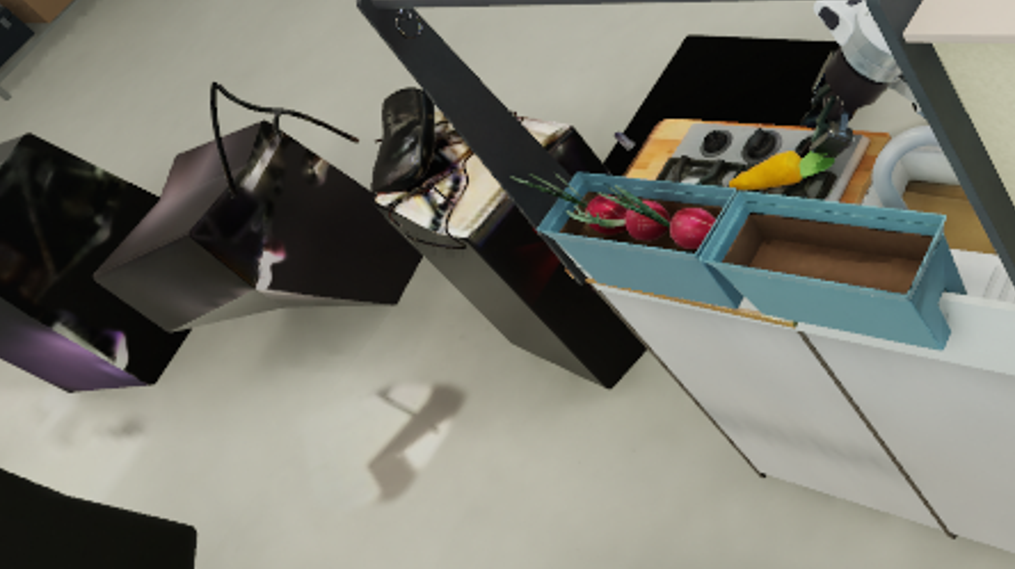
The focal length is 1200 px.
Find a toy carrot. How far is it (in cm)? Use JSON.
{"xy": [787, 174], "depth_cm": 148.8}
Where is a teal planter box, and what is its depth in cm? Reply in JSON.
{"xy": [828, 268], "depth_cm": 128.7}
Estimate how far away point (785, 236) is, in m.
1.341
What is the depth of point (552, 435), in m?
2.298
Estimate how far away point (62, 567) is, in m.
2.079
